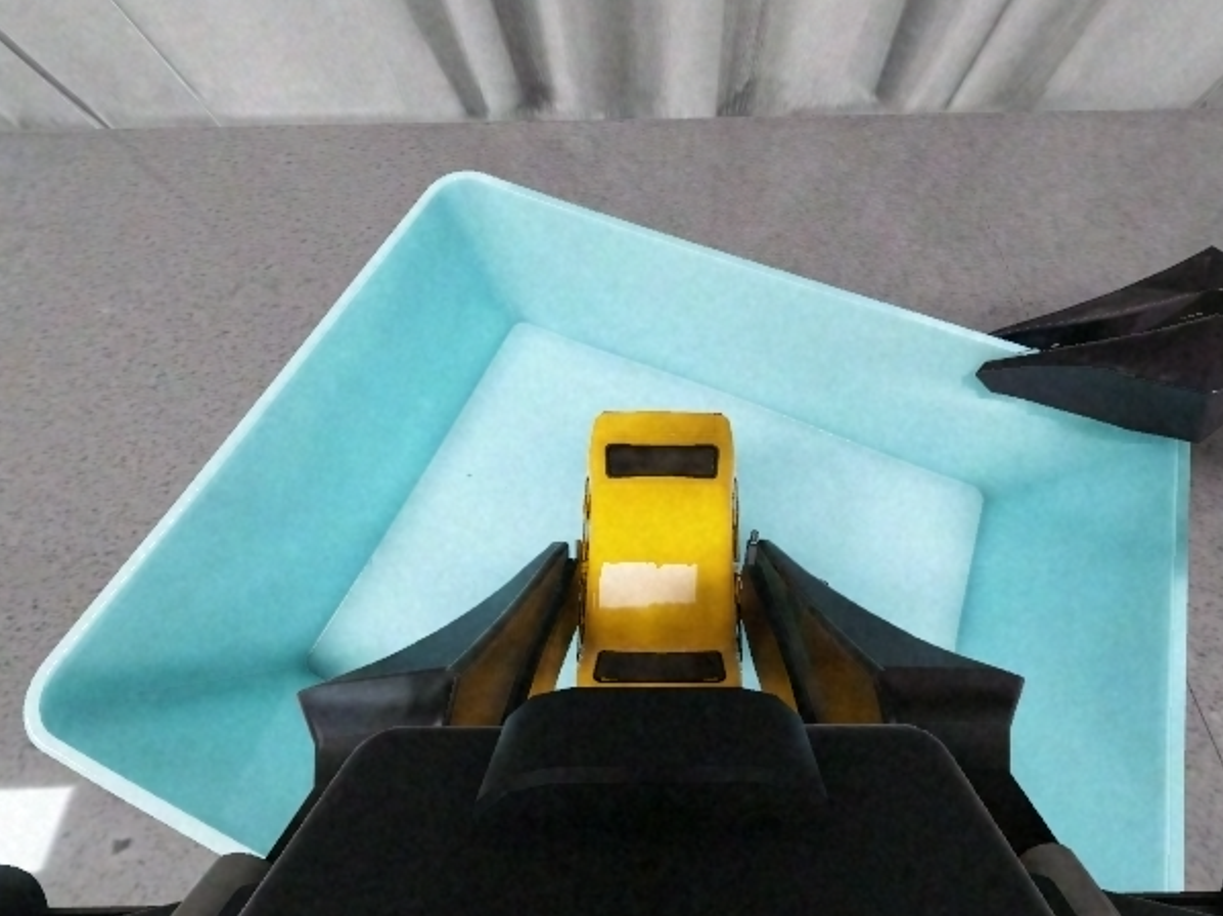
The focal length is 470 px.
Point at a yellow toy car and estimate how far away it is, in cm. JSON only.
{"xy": [688, 512], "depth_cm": 11.8}
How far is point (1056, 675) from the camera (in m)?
0.175
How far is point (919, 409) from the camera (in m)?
0.228
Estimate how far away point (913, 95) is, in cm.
39.7
